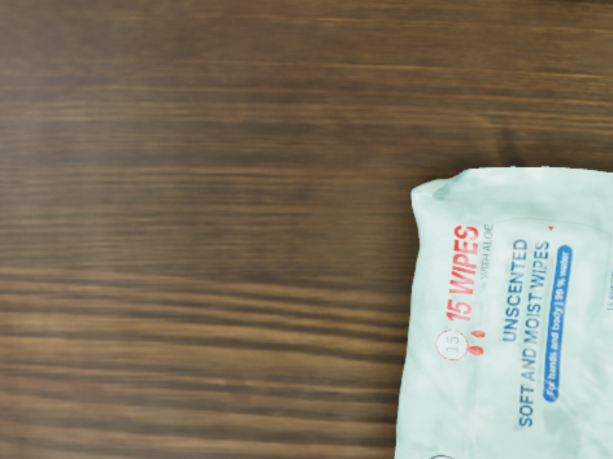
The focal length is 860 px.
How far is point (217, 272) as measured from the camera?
0.288m

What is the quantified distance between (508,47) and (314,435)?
14.6 cm

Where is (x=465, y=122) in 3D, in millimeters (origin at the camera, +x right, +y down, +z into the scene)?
(53, -36, 289)

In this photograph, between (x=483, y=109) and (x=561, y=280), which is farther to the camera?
(x=483, y=109)

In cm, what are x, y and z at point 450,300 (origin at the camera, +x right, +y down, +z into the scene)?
(4.5, 2.2, 27.6)

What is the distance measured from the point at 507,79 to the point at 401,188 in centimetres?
5.0

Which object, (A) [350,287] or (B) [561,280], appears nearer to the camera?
(B) [561,280]

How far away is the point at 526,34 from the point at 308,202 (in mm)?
91

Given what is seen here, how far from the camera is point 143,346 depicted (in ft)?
0.949

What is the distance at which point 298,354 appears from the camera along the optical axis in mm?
294

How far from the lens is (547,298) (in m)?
0.270

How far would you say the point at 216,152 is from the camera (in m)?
0.283

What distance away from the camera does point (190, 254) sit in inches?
11.29

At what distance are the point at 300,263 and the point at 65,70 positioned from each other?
0.326ft

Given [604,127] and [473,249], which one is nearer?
[473,249]

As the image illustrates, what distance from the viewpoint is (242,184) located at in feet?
0.936

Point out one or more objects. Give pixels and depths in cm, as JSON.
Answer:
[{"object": "wipes pack", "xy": [488, 392], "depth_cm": 27.9}]

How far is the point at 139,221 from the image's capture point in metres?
0.284
